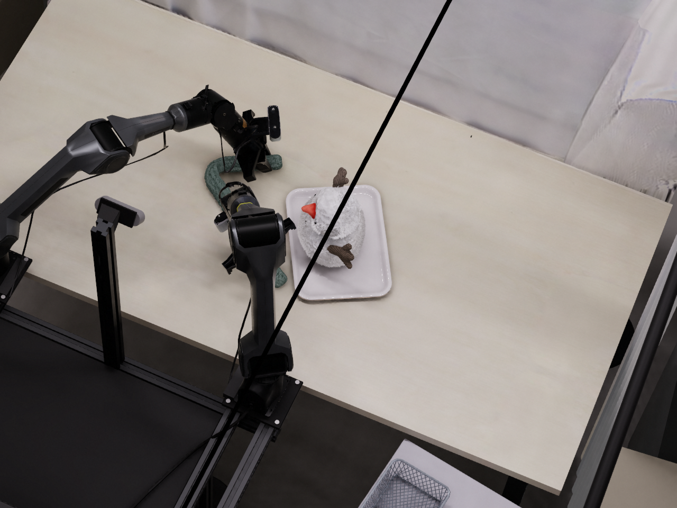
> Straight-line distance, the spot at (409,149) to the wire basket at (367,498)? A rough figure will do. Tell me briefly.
Somewhere around 0.8 metres.
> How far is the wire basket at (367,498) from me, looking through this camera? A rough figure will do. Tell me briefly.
Estimated at 3.6 metres.
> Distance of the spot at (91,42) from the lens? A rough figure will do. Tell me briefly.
That's 4.1 metres.
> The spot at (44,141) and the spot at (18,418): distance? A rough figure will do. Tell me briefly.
Approximately 0.6 metres.
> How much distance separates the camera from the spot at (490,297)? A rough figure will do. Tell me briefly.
Somewhere near 3.8 metres.
